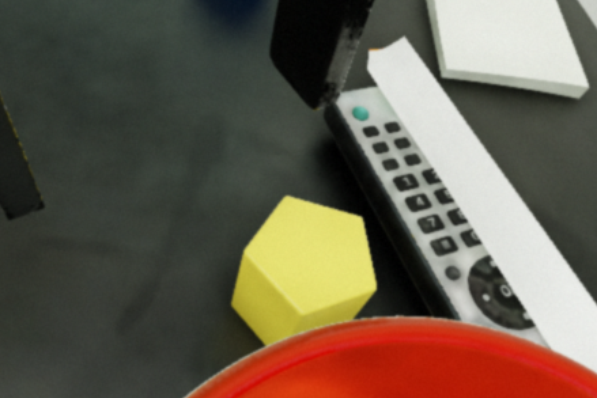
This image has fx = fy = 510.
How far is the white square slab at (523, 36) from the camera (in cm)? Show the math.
Real size ≈ 8.1 cm
Endpoints: (431, 22), (573, 45)
Size in the image = √((573 − 431)² + (45 − 22)²) = 144 px
Depth = focal length × real size / size in the image = 510 × 8.1 / 144 = 28.7 cm
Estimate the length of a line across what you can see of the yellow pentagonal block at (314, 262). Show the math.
Real size ≈ 5.2 cm
Endpoints: (259, 338), (351, 214)
Size in the image = √((351 − 259)² + (338 − 214)²) = 154 px
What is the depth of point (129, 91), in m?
0.23
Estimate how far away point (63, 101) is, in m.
0.22
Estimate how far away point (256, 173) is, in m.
0.21
